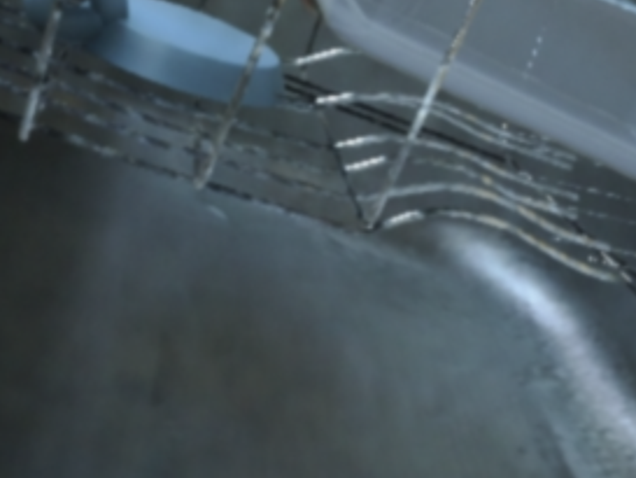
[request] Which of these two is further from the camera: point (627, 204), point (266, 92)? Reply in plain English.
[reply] That's point (627, 204).
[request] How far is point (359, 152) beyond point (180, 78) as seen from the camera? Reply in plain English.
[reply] That's about 23.3 centimetres.
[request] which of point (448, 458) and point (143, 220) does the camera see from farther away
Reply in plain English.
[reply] My answer is point (143, 220).
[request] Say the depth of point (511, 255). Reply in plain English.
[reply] Around 59.8 centimetres.
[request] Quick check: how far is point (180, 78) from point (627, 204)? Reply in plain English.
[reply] Looks like 27.8 centimetres.
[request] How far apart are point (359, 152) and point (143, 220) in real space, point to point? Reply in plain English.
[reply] Straight line: 14.1 centimetres.
